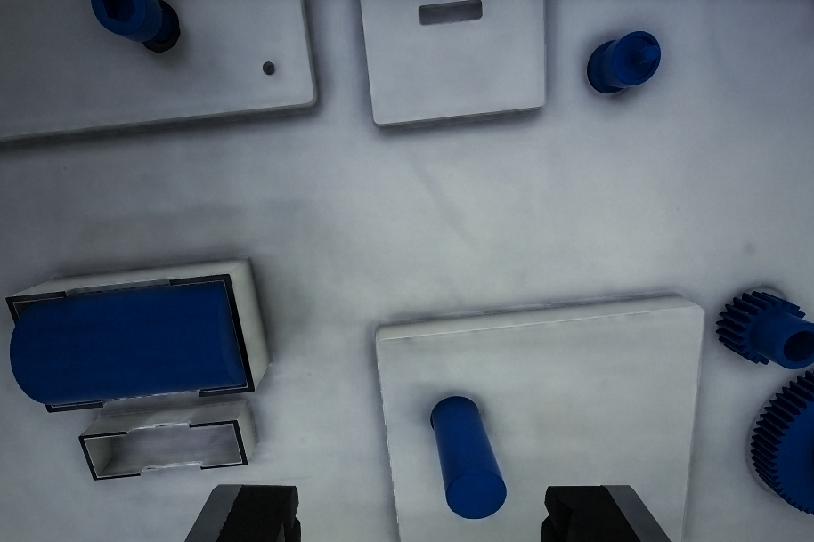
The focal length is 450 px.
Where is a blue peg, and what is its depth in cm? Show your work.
Pixel: (459, 430)
Edges: (444, 398), (484, 517)
Size in pixels = √((484 - 444)² + (517 - 398)²) = 126 px
Actual size ≈ 3.8 cm
Depth = focal length × actual size / size in pixels = 450 × 3.8 / 126 = 13.6 cm
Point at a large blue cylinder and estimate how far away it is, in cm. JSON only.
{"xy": [81, 339], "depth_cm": 12.3}
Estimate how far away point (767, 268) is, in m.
0.153
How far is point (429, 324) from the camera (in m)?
0.151
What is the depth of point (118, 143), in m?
0.137
